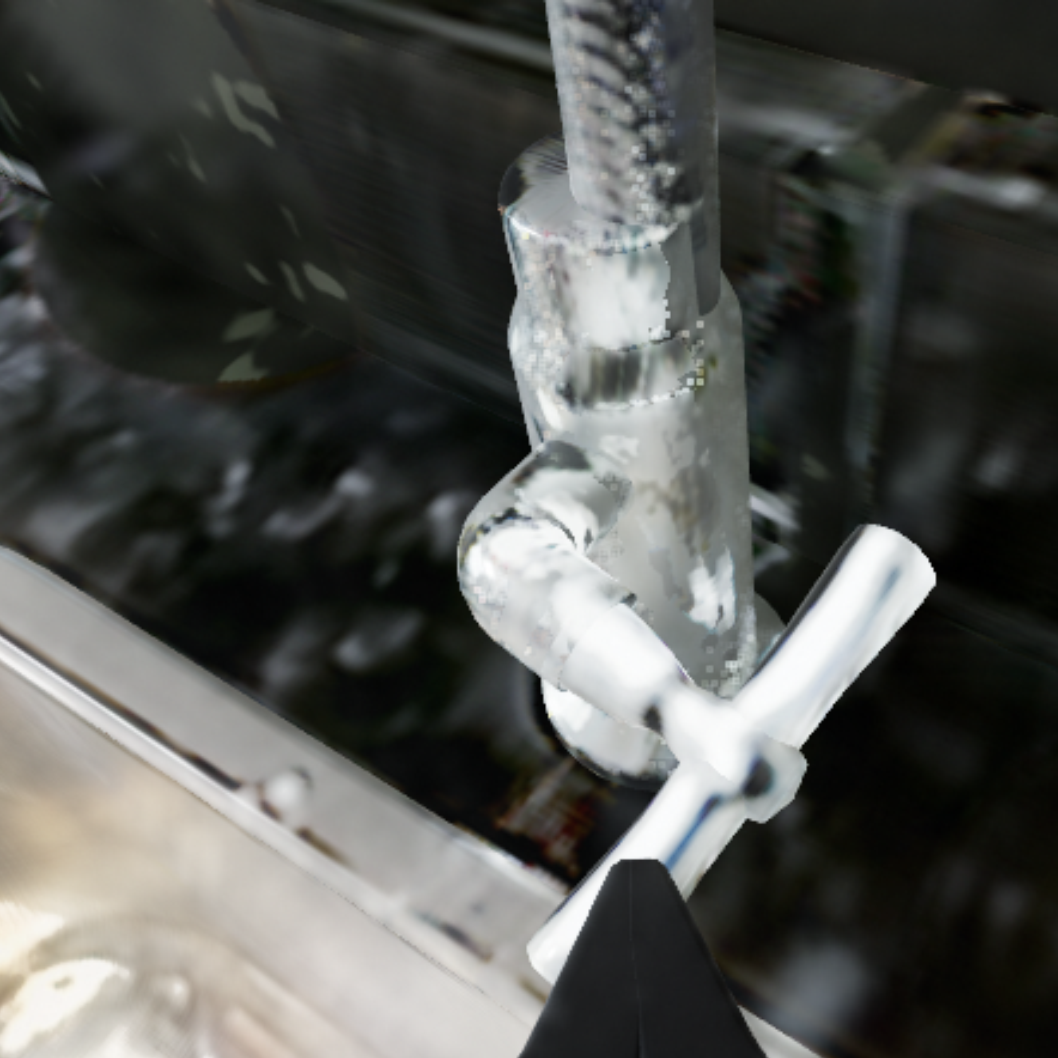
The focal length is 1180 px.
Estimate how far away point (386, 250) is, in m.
0.226
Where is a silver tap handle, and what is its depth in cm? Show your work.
Pixel: (771, 709)
Endpoints: (596, 620), (777, 811)
Size in pixels = sqrt((777 - 596)^2 + (811 - 620)^2) = 263 px
Physical size: about 2.7 cm
Depth = focal length * physical size / size in pixels = 1180 * 2.7 / 263 = 12.1 cm
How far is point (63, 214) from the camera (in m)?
0.303
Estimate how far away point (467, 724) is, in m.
0.202
